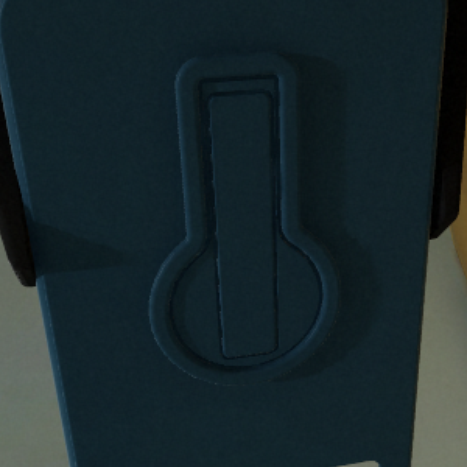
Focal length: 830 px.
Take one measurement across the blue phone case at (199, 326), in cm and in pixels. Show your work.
Actual span ≈ 7.8 cm
Opposite edges: (45, 331), (423, 321)
Span in the image = √((423 − 45)² + (331 − 321)²) = 378 px
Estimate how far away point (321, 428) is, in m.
0.187
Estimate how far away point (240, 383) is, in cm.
17.3
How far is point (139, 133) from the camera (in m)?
0.144
